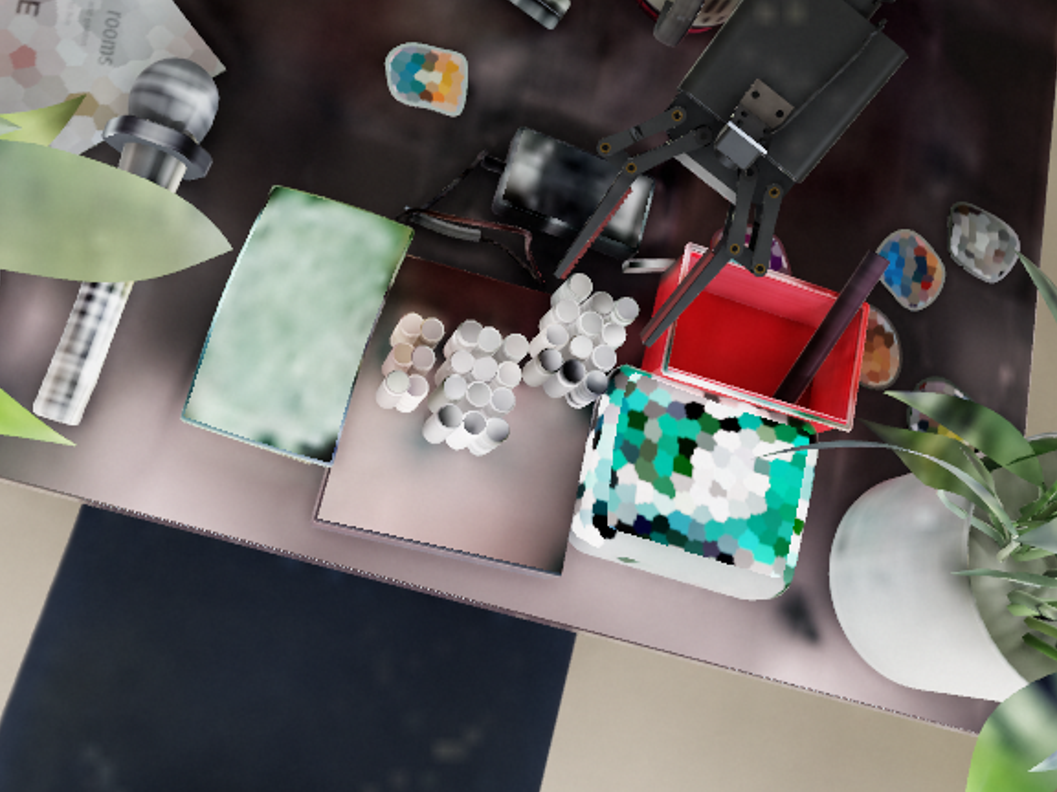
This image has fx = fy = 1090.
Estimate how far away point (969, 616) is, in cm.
61.2
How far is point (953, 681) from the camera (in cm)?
67.4
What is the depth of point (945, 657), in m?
0.65
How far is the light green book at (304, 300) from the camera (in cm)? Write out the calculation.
Physical span ≈ 16.0 cm
Edges: (254, 445), (339, 201)
Apparent span = √((339 − 254)² + (445 − 201)²) = 258 px
Depth = focal length × physical span ÷ apparent span = 1090 × 16.0 ÷ 258 = 67.6 cm
